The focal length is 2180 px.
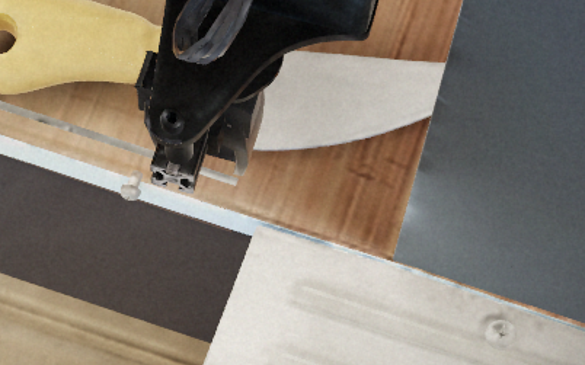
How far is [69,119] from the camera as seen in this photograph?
1.880 ft

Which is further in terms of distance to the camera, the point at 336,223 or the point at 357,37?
the point at 336,223

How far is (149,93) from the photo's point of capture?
1.658ft

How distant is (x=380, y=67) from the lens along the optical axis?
577mm

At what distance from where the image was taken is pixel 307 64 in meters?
0.576

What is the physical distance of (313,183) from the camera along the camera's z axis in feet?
1.869

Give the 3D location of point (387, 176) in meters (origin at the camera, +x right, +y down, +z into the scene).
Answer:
(0.025, -0.002, 0.572)

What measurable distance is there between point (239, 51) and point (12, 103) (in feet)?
0.341

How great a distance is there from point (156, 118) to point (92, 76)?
89 millimetres

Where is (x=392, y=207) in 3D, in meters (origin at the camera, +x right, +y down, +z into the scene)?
(0.026, 0.006, 0.568)

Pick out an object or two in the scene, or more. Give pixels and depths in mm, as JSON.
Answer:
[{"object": "knife", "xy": [72, 48], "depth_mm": 563}]

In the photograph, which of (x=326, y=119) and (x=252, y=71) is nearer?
(x=252, y=71)

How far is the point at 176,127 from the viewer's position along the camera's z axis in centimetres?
47.8

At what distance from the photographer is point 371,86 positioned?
0.576 metres

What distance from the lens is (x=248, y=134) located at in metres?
0.511

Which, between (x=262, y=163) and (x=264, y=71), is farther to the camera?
(x=262, y=163)

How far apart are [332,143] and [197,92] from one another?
0.304ft
